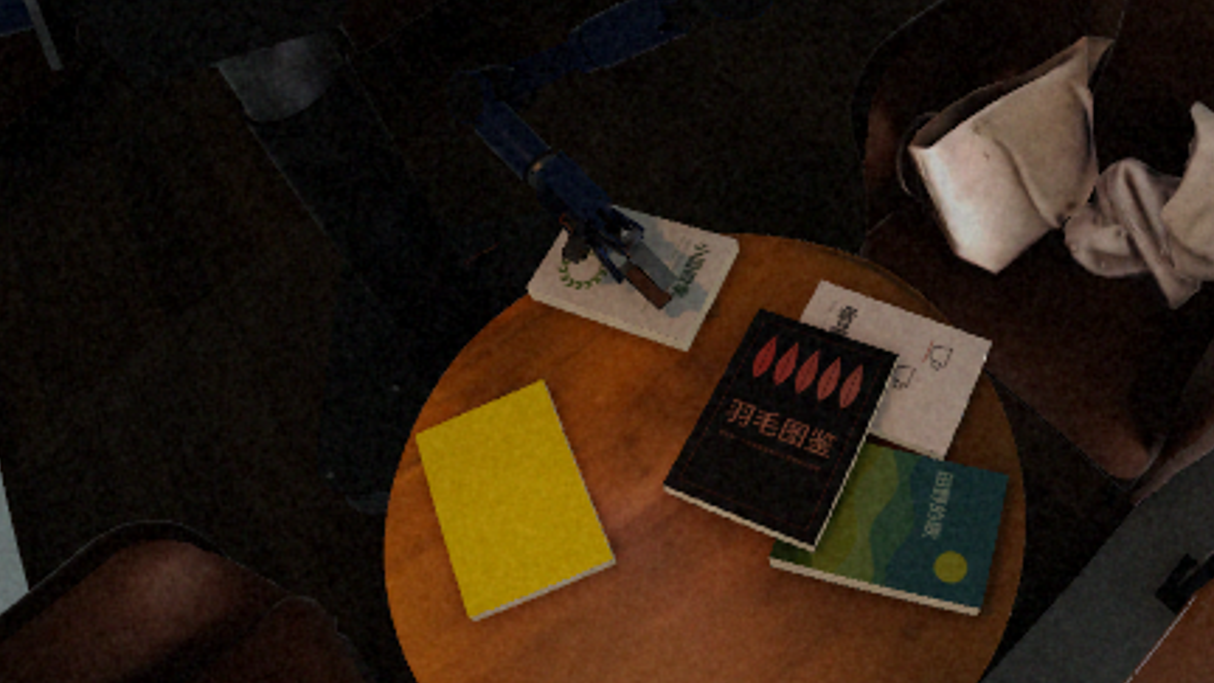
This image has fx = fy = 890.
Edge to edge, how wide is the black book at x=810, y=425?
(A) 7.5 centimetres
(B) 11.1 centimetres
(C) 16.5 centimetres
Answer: (C) 16.5 centimetres
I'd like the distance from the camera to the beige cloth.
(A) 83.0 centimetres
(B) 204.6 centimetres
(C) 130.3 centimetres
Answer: (C) 130.3 centimetres
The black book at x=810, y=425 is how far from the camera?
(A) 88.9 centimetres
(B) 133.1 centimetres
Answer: (A) 88.9 centimetres
